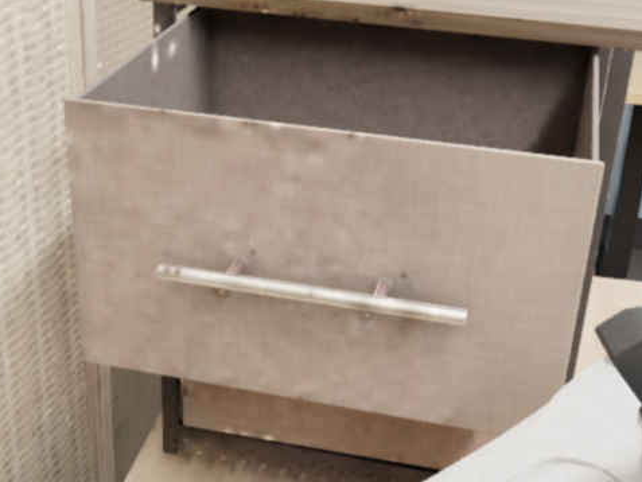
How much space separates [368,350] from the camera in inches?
27.90

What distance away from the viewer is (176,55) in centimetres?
85.6

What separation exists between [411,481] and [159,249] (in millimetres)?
428

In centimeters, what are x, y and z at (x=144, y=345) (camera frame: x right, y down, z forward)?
(-12.4, 7.3, 74.9)

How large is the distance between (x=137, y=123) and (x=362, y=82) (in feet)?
0.973

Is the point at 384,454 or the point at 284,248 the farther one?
the point at 384,454

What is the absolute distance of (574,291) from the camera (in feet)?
2.151

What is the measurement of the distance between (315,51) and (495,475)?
54.4cm

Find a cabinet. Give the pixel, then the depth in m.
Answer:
[439, 116], 0.917 m

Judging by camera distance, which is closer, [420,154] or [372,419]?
[420,154]

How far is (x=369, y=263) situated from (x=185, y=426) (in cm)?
44.4

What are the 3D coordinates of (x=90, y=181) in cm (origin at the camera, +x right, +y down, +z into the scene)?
(-15.1, -3.9, 69.8)

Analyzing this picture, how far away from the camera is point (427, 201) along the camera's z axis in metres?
0.651

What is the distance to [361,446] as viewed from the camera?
101.7cm

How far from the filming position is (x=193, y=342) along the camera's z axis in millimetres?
739

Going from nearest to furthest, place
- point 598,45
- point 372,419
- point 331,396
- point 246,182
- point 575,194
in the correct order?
point 575,194 < point 246,182 < point 331,396 < point 598,45 < point 372,419

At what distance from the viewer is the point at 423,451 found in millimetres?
1004

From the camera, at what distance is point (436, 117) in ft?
3.013
